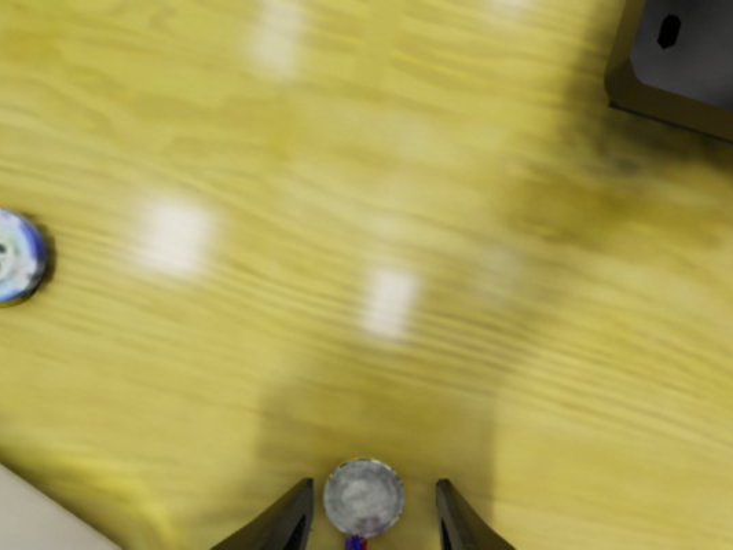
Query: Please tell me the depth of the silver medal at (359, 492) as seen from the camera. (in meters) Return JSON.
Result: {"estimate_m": 0.117}
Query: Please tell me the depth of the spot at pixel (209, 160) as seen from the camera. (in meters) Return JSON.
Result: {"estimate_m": 0.123}
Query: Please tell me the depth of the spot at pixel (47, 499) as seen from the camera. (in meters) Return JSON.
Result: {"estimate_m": 0.134}
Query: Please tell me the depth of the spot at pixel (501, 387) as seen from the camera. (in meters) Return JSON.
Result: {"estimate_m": 0.110}
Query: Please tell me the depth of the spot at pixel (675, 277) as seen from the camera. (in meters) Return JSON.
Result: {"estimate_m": 0.098}
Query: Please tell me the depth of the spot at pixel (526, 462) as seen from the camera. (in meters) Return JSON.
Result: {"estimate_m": 0.110}
